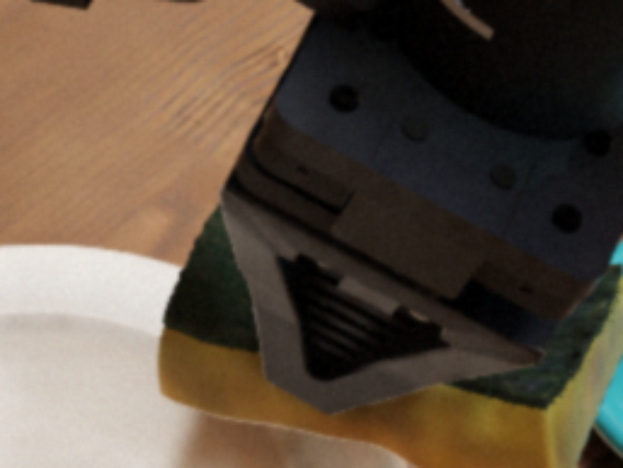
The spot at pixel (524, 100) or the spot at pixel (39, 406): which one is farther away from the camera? spot at pixel (39, 406)
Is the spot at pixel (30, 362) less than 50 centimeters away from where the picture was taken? No
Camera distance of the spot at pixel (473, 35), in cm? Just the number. 47.2
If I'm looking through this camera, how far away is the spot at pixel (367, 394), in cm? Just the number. 54.6
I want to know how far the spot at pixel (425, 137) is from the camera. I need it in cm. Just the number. 47.7
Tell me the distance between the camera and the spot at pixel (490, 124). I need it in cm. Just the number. 48.4
